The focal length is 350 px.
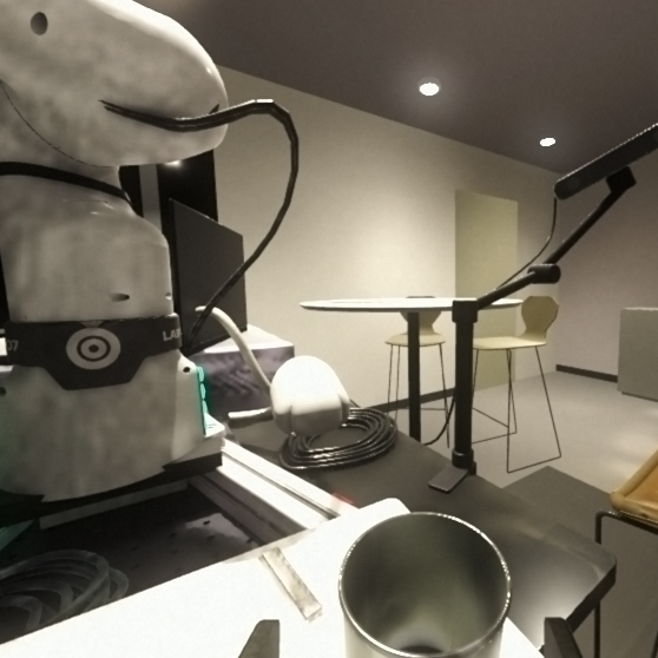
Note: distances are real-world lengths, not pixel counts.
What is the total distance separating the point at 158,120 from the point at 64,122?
7.9cm

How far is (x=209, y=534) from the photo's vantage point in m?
0.357

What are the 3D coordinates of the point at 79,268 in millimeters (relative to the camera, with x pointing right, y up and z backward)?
(-172, 48, -355)

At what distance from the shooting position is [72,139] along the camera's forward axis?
1.181 ft

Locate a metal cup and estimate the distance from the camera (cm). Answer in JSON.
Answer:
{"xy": [397, 653], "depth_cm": 9.9}

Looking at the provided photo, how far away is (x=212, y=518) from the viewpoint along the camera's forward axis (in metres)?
0.381

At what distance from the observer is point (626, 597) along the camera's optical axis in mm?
968

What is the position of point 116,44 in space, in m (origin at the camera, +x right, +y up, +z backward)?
(-0.126, 0.198, -0.300)

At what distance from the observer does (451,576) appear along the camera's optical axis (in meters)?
0.149

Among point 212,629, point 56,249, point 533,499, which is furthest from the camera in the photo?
point 533,499

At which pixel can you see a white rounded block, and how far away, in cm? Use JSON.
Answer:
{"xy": [303, 408], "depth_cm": 50.5}

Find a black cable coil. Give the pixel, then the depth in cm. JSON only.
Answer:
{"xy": [313, 462], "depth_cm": 45.8}

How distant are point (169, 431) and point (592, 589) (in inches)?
15.32

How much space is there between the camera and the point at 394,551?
0.155 metres

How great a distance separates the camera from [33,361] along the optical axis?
0.361m

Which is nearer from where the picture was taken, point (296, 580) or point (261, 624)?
point (261, 624)

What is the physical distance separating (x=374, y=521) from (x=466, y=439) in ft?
0.638

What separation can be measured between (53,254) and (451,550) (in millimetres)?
359

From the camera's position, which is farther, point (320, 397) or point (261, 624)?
point (320, 397)

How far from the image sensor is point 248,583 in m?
0.227
